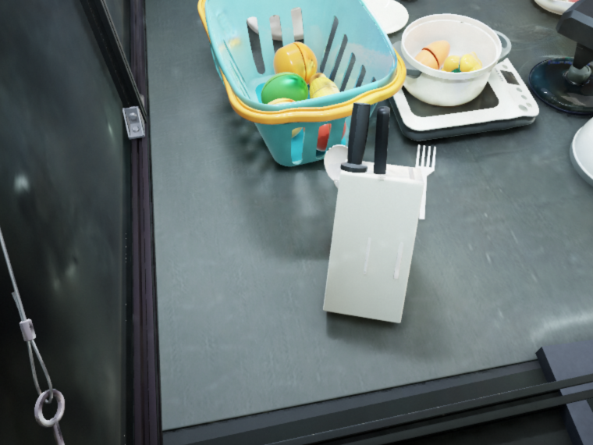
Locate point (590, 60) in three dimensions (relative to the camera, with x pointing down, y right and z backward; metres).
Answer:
(-0.197, 0.358, -0.611)

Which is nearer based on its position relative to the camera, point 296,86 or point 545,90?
point 296,86

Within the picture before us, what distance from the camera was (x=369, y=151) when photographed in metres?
0.630

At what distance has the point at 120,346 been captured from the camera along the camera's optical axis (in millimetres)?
467

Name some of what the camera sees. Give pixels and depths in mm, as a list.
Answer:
- black-handled utensil (357,149): 425 mm
- white knife block (381,199): 430 mm
- orange toy food (311,60): 661 mm
- dark knife handles (381,112): 412 mm

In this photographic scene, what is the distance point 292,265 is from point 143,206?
0.187 m

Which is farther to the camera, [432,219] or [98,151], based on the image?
[432,219]

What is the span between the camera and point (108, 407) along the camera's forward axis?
0.395 meters

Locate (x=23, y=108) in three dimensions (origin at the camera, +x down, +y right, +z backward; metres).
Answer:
(-0.076, -0.182, -0.336)

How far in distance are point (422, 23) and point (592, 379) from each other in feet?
1.471

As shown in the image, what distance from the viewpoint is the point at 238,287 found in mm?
526

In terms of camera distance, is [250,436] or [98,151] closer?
[250,436]

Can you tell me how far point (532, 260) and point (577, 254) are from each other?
0.163ft

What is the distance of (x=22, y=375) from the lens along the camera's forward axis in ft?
0.893

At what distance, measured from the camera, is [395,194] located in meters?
0.426

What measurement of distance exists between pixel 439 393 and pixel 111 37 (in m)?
0.493

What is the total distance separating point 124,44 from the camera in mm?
754

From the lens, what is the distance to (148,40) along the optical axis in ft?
2.556
